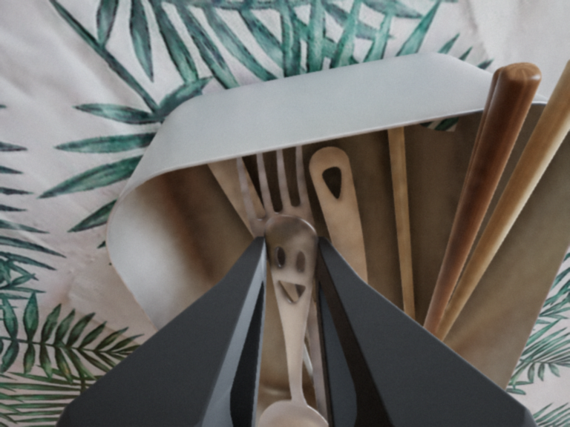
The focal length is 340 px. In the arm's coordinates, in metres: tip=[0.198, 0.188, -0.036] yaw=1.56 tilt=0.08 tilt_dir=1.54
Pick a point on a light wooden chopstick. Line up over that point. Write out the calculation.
Light wooden chopstick: at (398, 133)
Going straight down, the gripper lands at: (283, 200)
Error right in the image ≈ 0.043 m
Error up in the image ≈ 0.028 m
Image right, in the arm's axes = (cos(yaw), sin(yaw)) = (cos(1.56), sin(1.56)) = (0.011, 1.000)
Image up, in the arm's axes = (-sin(yaw), cos(yaw)) = (-1.000, 0.011)
Move = error right * image right + error up * image up = 0.043 * (0.011, 1.000) + 0.028 * (-1.000, 0.011) = (-0.028, 0.043) m
Goal = tip + move = (0.198, 0.188) + (-0.028, 0.043) = (0.170, 0.231) m
Distance to move = sqrt((-0.028)^2 + 0.043^2) = 0.051 m
Lined up before the move (within 0.02 m)? 0.051 >= 0.02, so no
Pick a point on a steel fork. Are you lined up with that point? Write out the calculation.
Steel fork: at (253, 220)
Going straight down, the gripper lands at: (283, 200)
Error right in the image ≈ -0.013 m
Error up in the image ≈ -0.006 m
Image right, in the arm's axes = (cos(yaw), sin(yaw)) = (cos(1.56), sin(1.56)) = (0.011, 1.000)
Image up, in the arm's axes = (-sin(yaw), cos(yaw)) = (-1.000, 0.011)
Move = error right * image right + error up * image up = -0.013 * (0.011, 1.000) + (-0.006) * (-1.000, 0.011) = (0.006, -0.013) m
Goal = tip + move = (0.198, 0.188) + (0.006, -0.013) = (0.204, 0.175) m
Distance to move = sqrt(0.006^2 + (-0.013)^2) = 0.014 m
Lined up (within 0.02 m)? 0.014 < 0.02, so yes
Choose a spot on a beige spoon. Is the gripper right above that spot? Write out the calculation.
Beige spoon: at (337, 209)
Going straight down, the gripper lands at: (283, 200)
Error right in the image ≈ 0.021 m
Error up in the image ≈ 0.001 m
Image right, in the arm's axes = (cos(yaw), sin(yaw)) = (cos(1.56), sin(1.56)) = (0.011, 1.000)
Image up, in the arm's axes = (-sin(yaw), cos(yaw)) = (-1.000, 0.011)
Move = error right * image right + error up * image up = 0.021 * (0.011, 1.000) + 0.001 * (-1.000, 0.011) = (-0.001, 0.021) m
Goal = tip + move = (0.198, 0.188) + (-0.001, 0.021) = (0.197, 0.209) m
Distance to move = sqrt((-0.001)^2 + 0.021^2) = 0.021 m
Lined up (within 0.02 m)? 0.021 >= 0.02, so no
